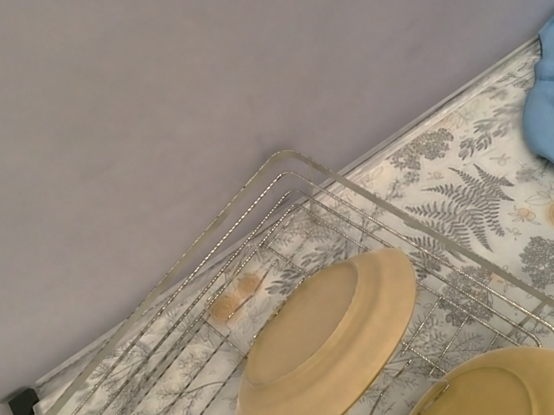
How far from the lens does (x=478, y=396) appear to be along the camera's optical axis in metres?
0.353

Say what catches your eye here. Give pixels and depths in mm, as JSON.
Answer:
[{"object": "metal wire dish rack", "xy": [89, 368], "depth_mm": 413}, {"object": "beige plate", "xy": [367, 312], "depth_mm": 340}]

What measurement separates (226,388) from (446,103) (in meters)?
0.451

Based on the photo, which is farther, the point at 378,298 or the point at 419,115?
the point at 419,115

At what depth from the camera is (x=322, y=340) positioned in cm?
34.7

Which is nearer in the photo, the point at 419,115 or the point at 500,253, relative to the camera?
the point at 500,253

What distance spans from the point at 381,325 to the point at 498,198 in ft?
0.954

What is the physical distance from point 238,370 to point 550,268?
1.125ft

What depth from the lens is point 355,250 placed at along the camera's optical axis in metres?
0.538

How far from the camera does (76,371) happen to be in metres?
0.547

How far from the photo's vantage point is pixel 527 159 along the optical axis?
0.553m

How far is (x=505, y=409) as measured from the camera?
0.321 metres

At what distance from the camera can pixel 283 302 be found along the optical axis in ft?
1.448

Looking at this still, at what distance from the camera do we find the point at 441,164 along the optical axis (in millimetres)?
569

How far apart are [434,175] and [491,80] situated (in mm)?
183

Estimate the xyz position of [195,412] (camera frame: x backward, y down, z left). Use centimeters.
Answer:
(-48.6, 21.7, 8.6)

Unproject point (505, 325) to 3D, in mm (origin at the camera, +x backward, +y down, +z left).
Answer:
(-475, 119, -229)

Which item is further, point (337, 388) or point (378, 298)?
point (378, 298)
